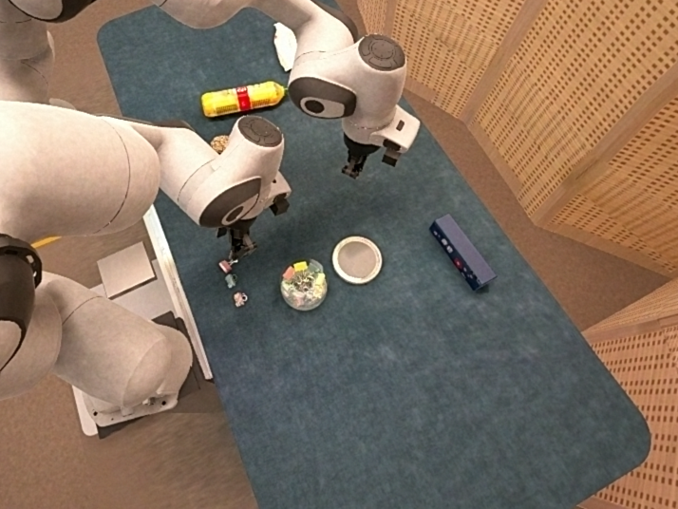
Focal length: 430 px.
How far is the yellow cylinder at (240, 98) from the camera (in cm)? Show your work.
True size ≈ 21.2 cm
Edges: (203, 106), (283, 90)
Size in pixels = √((283 − 203)² + (106 − 90)²) = 82 px
Distance from the camera = focal length × true size / size in pixels = 430 × 21.2 / 82 = 111.2 cm
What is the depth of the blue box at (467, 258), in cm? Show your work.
True size ≈ 16.3 cm
Edges: (438, 218), (486, 284)
Size in pixels = √((486 − 438)² + (284 − 218)²) = 82 px
Distance from the camera = focal length × true size / size in pixels = 430 × 16.3 / 82 = 85.5 cm
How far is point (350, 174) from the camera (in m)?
0.825
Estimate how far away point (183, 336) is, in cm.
89.2
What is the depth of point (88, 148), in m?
0.333
